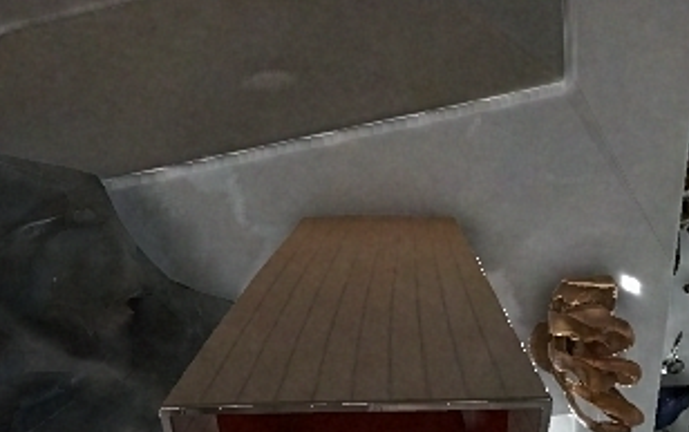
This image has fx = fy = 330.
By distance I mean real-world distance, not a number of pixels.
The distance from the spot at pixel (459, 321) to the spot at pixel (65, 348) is 127mm.
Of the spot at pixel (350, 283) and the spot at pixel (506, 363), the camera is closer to the spot at pixel (506, 363).
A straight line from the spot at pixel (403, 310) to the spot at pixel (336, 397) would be 28mm long.
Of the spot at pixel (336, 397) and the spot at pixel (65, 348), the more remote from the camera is the spot at pixel (65, 348).
